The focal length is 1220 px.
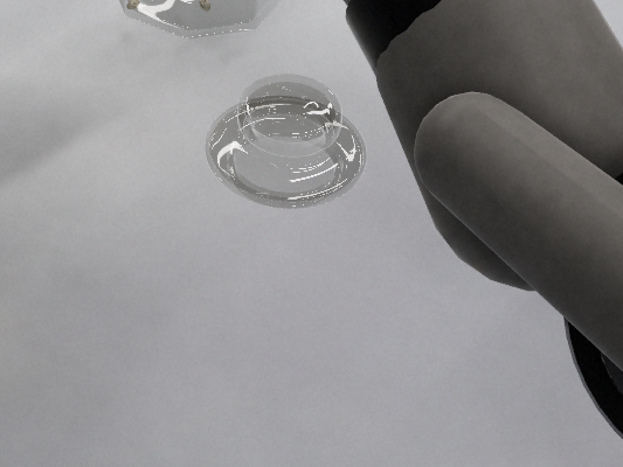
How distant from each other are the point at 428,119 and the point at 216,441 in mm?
317

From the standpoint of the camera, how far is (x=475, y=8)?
0.33 metres

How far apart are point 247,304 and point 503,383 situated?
0.14 meters

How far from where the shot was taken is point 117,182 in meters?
0.73

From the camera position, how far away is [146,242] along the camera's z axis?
695 millimetres

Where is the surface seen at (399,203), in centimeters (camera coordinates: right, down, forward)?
(5.3, -1.8, 73.7)

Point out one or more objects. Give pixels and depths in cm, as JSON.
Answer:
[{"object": "clear jar lid", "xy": [277, 155], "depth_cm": 70.6}]

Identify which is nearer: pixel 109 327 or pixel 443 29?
pixel 443 29

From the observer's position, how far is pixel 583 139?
319 millimetres

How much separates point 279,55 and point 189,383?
288 millimetres

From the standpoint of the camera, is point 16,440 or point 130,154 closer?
point 16,440

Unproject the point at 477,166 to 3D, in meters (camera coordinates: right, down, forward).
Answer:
(0.042, -0.017, 0.309)

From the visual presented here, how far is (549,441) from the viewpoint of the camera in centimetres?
62.1

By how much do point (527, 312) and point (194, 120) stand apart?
24.4 centimetres

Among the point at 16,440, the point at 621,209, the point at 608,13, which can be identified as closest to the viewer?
the point at 621,209

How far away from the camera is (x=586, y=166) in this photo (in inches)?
11.92

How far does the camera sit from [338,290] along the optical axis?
682mm

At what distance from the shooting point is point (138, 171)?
737mm
